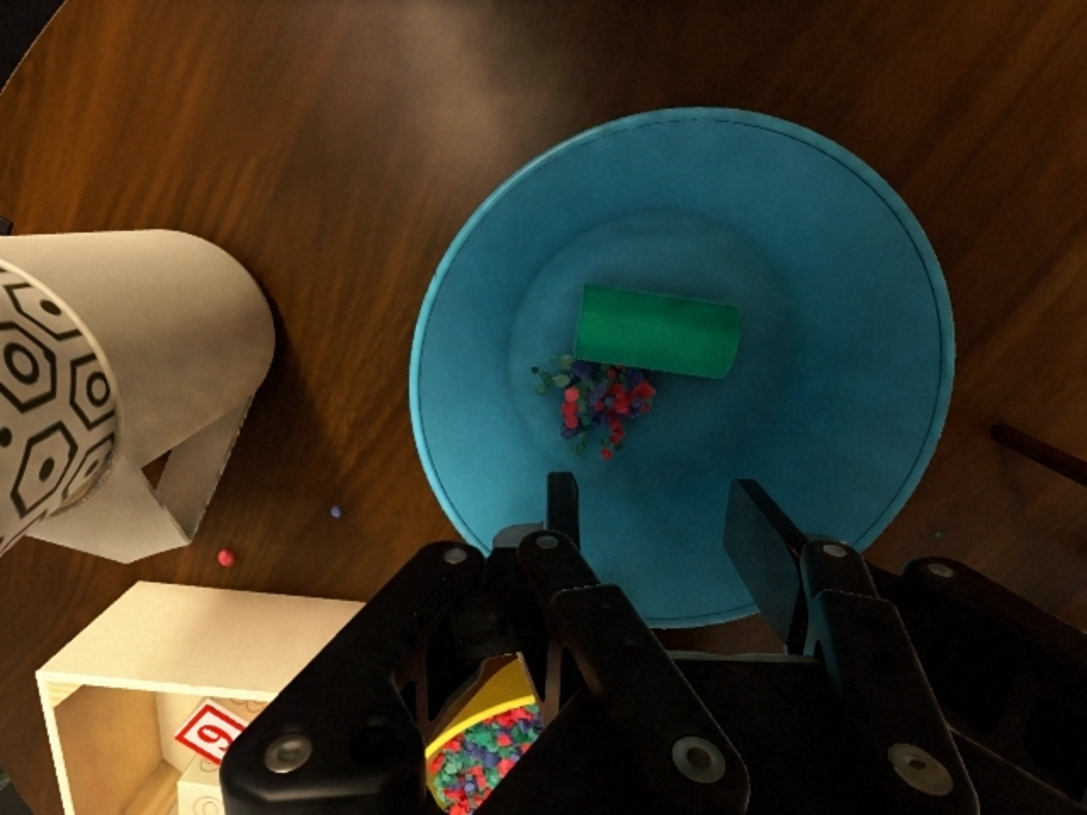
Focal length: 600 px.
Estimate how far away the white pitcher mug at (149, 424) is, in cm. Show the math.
True span: about 10.8 cm
Edges: (131, 231), (161, 551)
Span in the image = sqrt((161 - 131)^2 + (551 - 231)^2) = 321 px
Distance from the camera = focal length * true span / span in the image = 600 * 10.8 / 321 = 20.2 cm
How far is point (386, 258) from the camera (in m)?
0.247
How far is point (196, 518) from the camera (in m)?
0.209
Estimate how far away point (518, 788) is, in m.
0.072
